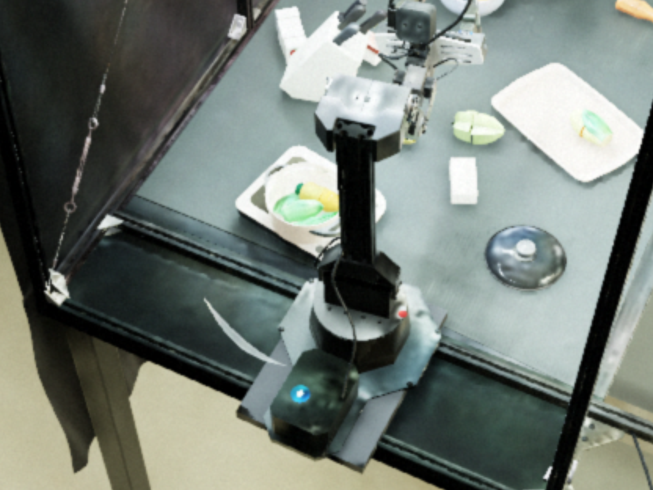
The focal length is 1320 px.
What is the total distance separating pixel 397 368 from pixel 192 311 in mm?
307

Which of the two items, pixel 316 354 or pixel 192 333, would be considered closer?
pixel 316 354

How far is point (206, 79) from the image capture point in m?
2.10

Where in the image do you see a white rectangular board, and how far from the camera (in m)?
(536, 98), 2.090 m

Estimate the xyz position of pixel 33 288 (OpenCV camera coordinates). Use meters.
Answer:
(-0.407, 0.060, 1.825)

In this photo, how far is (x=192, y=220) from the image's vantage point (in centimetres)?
195.0

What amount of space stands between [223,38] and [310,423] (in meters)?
0.76

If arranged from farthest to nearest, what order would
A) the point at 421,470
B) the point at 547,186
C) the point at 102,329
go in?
1. the point at 547,186
2. the point at 102,329
3. the point at 421,470

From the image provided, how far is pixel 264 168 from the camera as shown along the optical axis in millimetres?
2009

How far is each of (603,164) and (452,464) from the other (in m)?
0.57

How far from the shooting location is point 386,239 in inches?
75.80

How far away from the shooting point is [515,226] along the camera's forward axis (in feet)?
6.34

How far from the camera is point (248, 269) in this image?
1.88 metres

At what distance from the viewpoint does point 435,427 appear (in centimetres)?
173.8

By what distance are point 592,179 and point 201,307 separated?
61.8 centimetres

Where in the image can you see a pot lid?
[523,270]

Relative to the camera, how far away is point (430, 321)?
180.1cm

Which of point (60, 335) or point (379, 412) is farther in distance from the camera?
point (60, 335)

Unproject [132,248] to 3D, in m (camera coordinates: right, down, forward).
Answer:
(-0.283, 0.006, 1.919)
